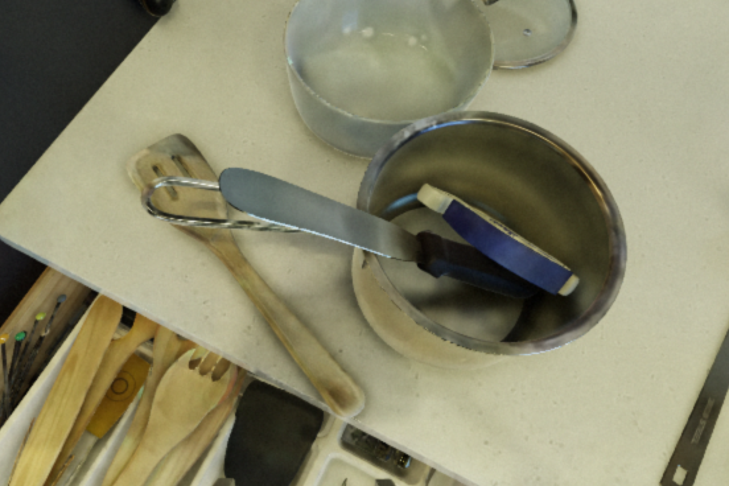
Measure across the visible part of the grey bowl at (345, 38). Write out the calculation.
Actual size ≈ 18.8 cm
Edges: (293, 97), (474, 2)
Size in the image = √((474 - 293)² + (97 - 2)²) = 204 px
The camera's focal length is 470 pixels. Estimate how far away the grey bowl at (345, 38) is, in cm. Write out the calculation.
Distance = focal length · actual size / size in the image = 470 · 18.8 / 204 = 43.3 cm
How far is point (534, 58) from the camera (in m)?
0.475
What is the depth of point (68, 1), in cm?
38.1
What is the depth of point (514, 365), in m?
0.373
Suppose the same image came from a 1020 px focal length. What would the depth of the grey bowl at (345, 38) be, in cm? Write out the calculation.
Distance = focal length · actual size / size in the image = 1020 · 18.8 / 204 = 94.0 cm
